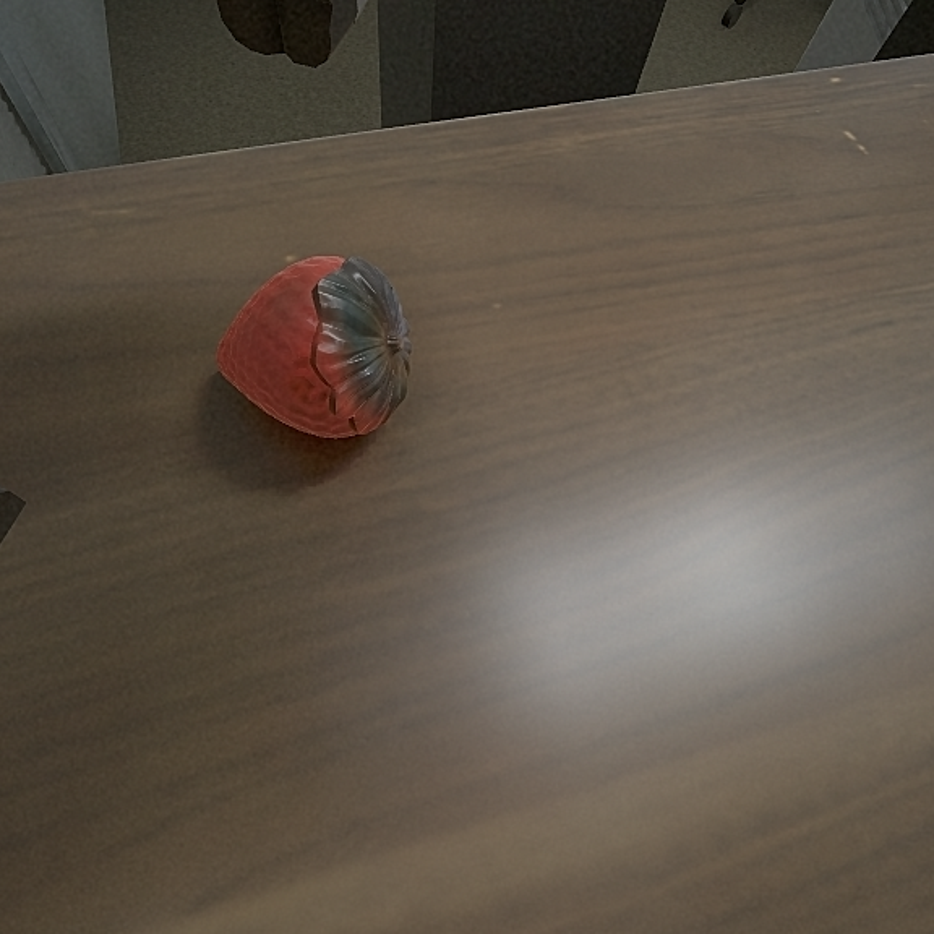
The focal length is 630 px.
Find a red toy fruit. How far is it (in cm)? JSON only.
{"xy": [333, 378], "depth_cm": 13.4}
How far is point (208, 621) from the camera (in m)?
0.144
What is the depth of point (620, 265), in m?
0.198
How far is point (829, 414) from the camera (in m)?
0.177
